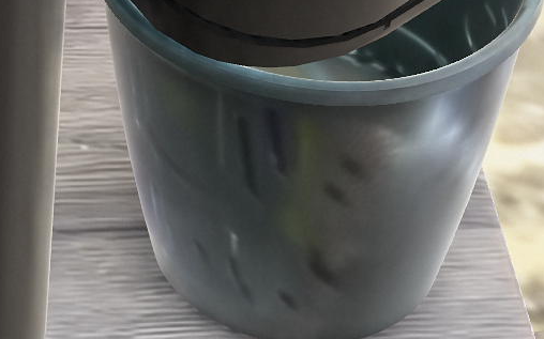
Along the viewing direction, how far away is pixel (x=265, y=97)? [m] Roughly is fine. ~1.2 m
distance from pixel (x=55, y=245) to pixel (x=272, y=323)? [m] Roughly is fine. ~0.1 m
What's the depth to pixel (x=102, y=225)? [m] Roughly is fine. ~1.3 m
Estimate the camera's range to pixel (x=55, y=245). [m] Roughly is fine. ~1.3 m
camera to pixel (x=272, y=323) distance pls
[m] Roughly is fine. ~1.3 m
